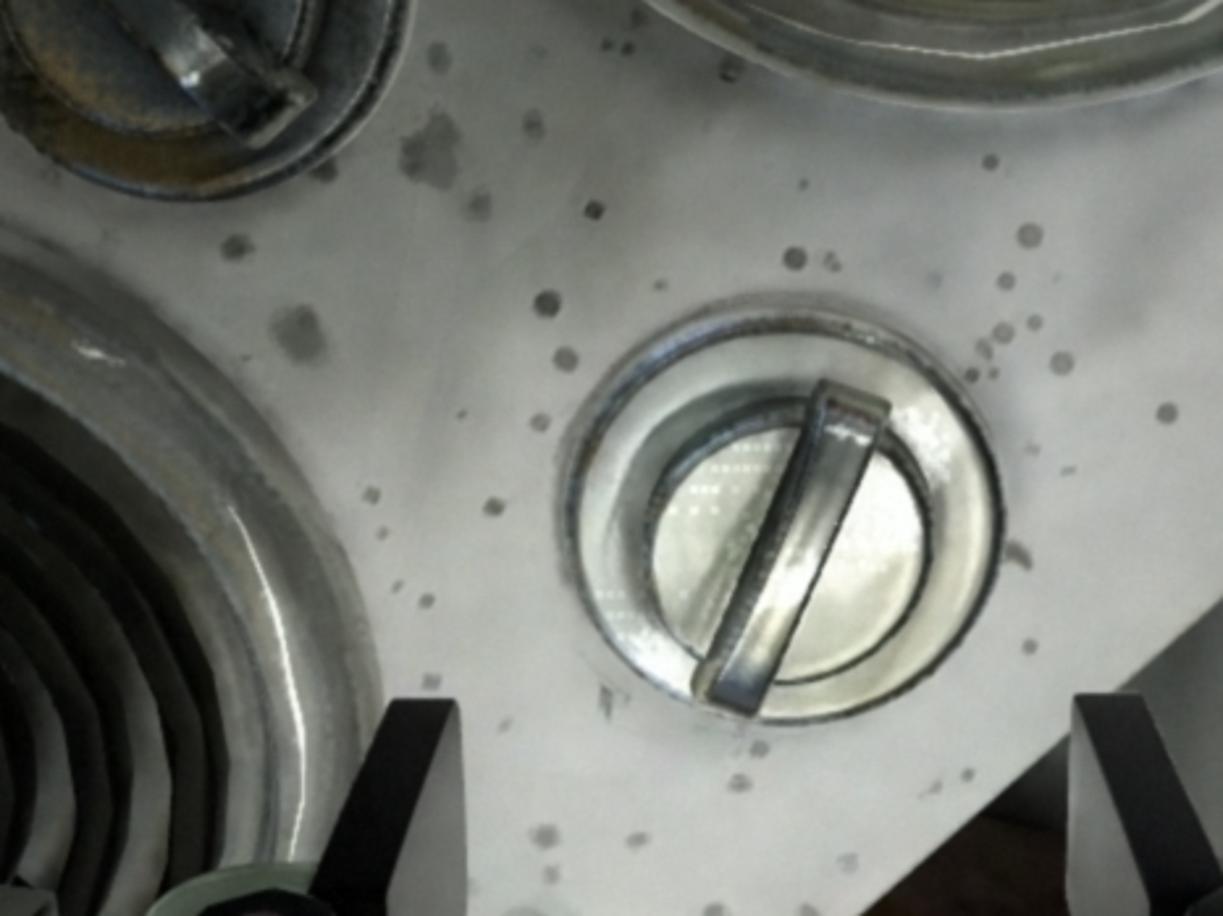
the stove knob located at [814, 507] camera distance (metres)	0.219
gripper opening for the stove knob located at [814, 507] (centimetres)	3.5
